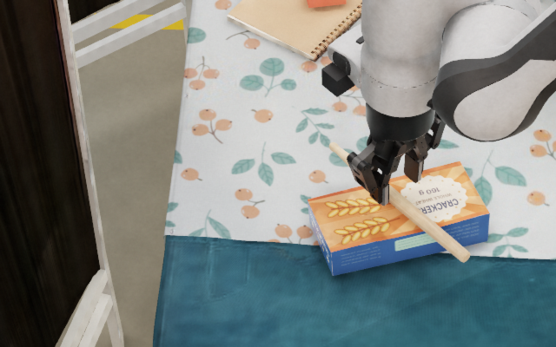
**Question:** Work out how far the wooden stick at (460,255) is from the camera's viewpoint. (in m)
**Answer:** 1.55

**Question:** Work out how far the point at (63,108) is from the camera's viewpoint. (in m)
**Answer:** 1.90

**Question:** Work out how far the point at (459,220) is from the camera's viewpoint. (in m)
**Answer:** 1.59

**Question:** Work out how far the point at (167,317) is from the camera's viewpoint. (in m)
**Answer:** 1.58

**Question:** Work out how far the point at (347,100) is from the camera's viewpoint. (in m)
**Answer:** 1.79

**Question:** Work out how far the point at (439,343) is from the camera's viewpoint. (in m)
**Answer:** 1.55

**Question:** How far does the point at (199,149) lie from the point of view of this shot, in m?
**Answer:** 1.74

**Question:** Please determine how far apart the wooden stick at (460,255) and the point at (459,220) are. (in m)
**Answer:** 0.06

